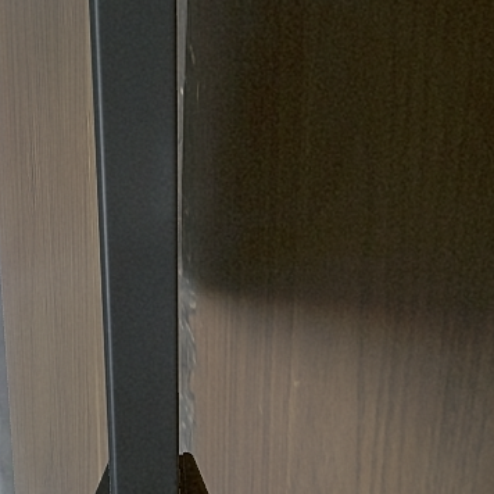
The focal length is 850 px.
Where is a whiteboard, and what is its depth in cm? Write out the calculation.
Location: (146, 379)
Edges: (99, 258), (177, 257)
Size in the image = √((177 - 99)² + (258 - 257)²) = 78 px
Actual size ≈ 1.0 cm
Depth = focal length · actual size / size in the image = 850 · 1.0 / 78 = 10.9 cm
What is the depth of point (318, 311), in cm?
27.9
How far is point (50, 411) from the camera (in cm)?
55.4
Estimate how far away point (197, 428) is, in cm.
37.0
